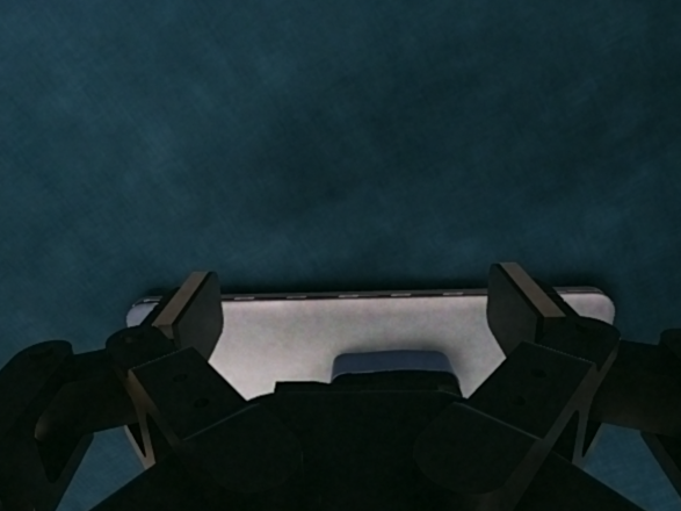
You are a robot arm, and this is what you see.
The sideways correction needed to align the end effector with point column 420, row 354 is 0.031 m to the right.
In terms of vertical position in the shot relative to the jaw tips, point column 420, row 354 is further down.
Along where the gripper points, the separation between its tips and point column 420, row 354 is 0.033 m.
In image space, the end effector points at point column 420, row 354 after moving down.
